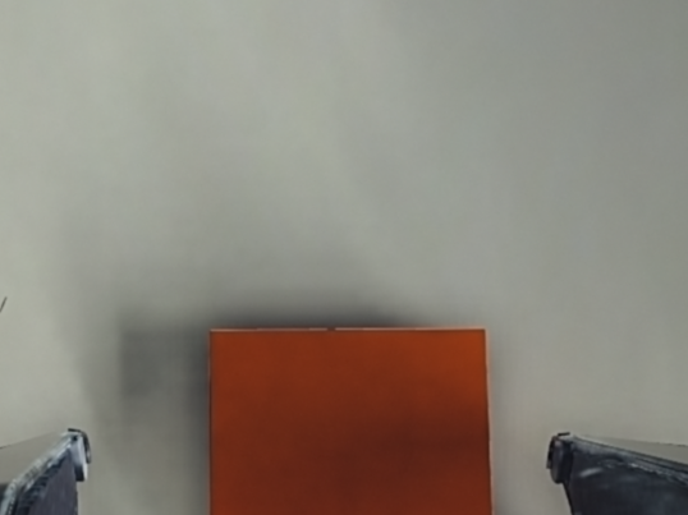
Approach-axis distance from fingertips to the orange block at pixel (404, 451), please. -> Around 5 millimetres.
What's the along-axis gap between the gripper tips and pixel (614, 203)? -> Around 34 millimetres.
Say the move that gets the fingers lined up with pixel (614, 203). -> Right: 41 millimetres and up: 18 millimetres.
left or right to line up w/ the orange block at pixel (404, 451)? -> Right.
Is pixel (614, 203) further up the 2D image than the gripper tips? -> Yes.
